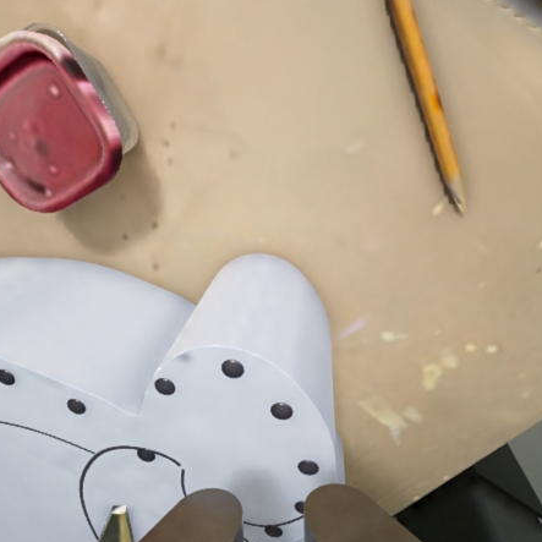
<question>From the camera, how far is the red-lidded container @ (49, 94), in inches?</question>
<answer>6.3 inches</answer>
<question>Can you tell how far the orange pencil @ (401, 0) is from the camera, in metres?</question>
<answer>0.157 metres</answer>
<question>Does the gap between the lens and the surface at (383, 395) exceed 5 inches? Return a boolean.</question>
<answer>True</answer>
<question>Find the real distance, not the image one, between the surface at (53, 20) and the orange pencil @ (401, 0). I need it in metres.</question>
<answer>0.181 metres</answer>
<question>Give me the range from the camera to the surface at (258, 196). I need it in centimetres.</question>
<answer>21.2 centimetres</answer>
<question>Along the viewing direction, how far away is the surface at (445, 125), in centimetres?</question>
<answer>17.6 centimetres</answer>
